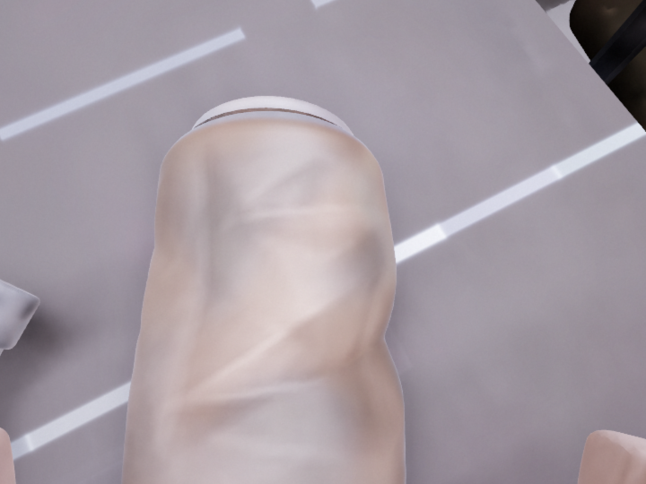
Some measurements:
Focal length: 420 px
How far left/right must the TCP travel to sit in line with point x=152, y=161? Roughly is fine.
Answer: Left 6 cm
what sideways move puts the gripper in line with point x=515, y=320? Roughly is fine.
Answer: Right 8 cm
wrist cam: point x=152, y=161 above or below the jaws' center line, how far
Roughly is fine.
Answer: Up 7 cm
